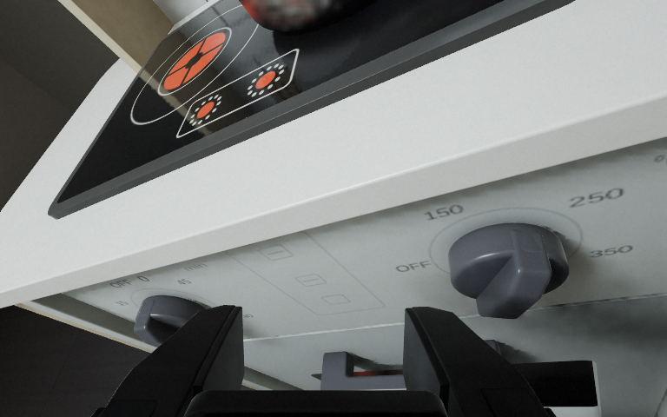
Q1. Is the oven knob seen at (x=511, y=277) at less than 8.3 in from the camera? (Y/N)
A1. Y.

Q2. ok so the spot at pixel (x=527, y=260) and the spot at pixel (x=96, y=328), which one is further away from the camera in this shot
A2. The spot at pixel (x=96, y=328).

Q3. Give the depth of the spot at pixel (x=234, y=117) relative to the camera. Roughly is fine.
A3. 6 in.

